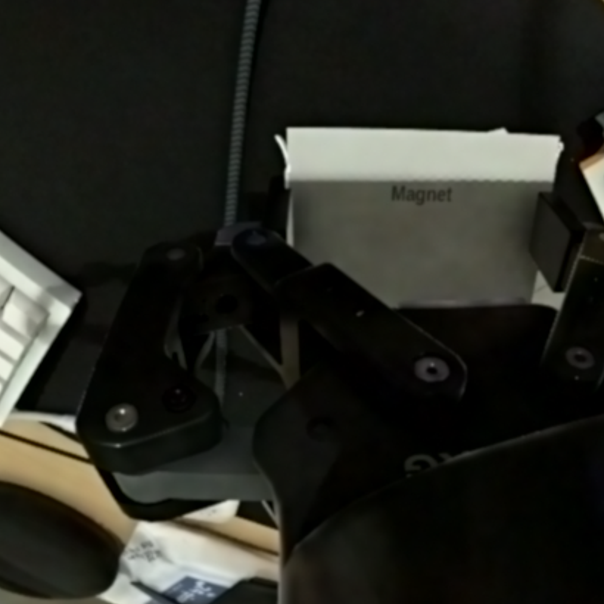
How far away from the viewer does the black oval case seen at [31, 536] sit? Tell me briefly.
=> Maybe 36.0 cm.
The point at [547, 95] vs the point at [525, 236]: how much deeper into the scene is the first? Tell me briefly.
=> Roughly 3.1 cm farther from the camera.
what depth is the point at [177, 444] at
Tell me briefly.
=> Approximately 7.8 cm.
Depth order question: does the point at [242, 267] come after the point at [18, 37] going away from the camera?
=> no
